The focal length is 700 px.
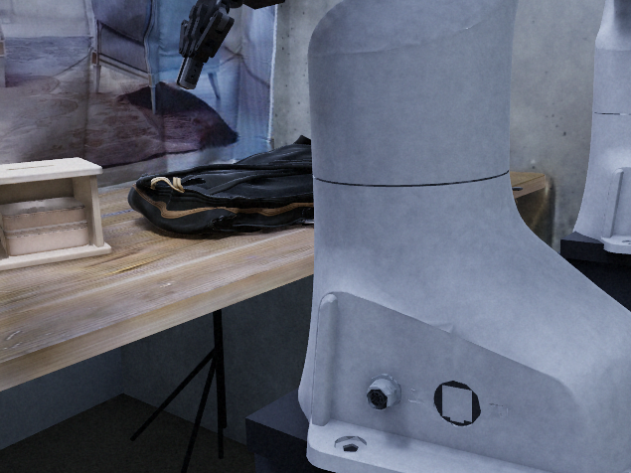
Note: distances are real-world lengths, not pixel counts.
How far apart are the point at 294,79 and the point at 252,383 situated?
0.88m

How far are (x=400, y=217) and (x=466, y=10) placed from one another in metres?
0.10

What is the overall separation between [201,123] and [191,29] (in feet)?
2.10

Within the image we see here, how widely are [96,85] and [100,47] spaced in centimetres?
7.0

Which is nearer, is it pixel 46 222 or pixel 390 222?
pixel 390 222

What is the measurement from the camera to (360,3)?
352mm

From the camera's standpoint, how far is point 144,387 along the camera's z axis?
94.53 inches

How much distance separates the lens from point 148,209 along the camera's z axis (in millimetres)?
990

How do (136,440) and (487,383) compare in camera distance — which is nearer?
(487,383)

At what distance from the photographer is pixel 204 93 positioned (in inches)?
61.89

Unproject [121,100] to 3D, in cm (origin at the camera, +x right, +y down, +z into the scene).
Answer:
(-37.5, -26.3, 133.9)

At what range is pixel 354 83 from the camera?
1.135ft

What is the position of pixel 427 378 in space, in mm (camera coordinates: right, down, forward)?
(55, 70, 347)

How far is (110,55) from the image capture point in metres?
1.28

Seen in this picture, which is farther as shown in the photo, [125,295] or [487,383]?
[125,295]

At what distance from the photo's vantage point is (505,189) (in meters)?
0.37

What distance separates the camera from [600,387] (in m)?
0.32
